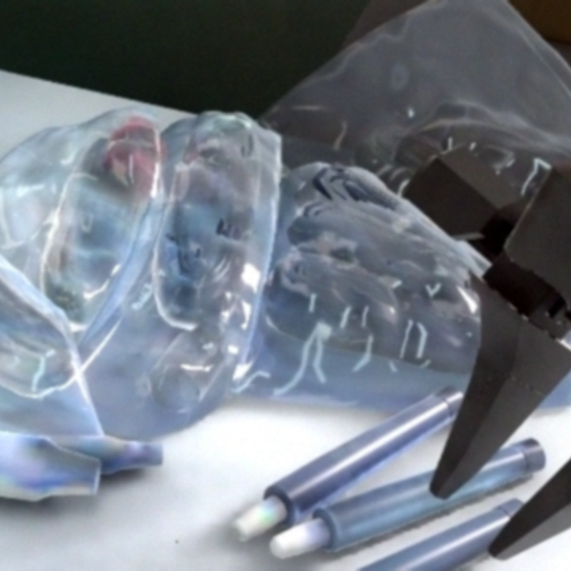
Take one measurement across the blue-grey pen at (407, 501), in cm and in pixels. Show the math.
Actual size ≈ 1.5 cm
Endpoints: (400, 480), (414, 520)
Size in the image = sqrt((414 - 400)^2 + (520 - 480)^2) = 42 px
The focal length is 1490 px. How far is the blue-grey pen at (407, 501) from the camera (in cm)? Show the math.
Distance from the camera = focal length * actual size / size in the image = 1490 * 1.5 / 42 = 53.2 cm
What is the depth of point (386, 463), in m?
0.58
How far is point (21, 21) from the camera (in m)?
1.58
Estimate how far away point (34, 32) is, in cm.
156.5
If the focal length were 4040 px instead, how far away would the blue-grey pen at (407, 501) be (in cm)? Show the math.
Distance from the camera = focal length * actual size / size in the image = 4040 * 1.5 / 42 = 144.3 cm
